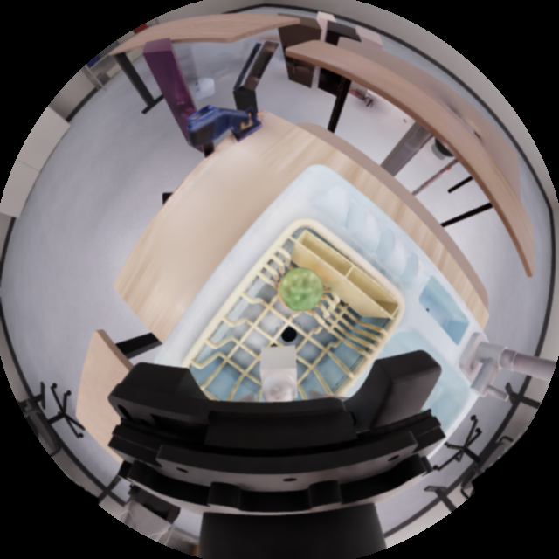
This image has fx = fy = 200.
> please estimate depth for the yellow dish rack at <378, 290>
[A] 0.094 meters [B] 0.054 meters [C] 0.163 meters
C
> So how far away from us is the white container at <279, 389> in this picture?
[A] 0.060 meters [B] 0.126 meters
B
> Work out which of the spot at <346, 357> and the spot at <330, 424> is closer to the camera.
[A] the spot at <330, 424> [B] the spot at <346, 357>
A
